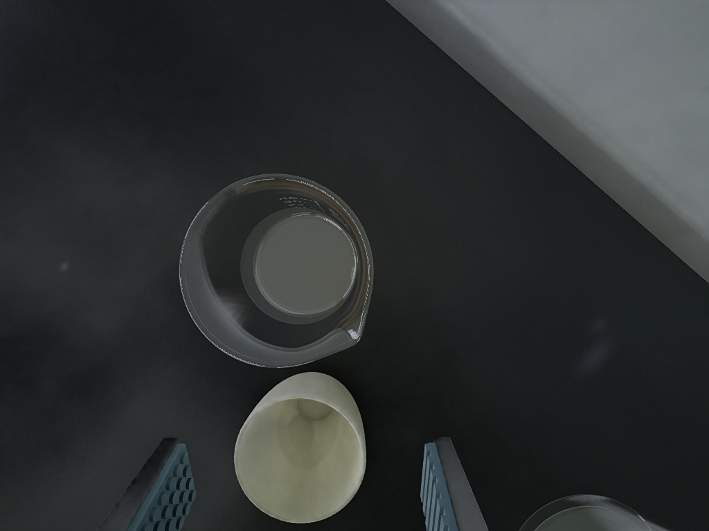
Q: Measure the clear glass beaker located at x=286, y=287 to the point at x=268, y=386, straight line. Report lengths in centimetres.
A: 5.3
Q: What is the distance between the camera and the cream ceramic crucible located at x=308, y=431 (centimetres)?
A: 15.2
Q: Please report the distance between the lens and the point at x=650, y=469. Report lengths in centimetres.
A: 15.7
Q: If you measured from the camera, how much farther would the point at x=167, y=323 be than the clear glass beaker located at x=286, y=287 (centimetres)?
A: 2.3
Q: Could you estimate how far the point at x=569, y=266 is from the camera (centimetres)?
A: 15.4
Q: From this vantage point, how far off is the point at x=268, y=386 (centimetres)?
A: 15.7
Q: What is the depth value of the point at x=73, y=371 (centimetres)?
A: 15.7
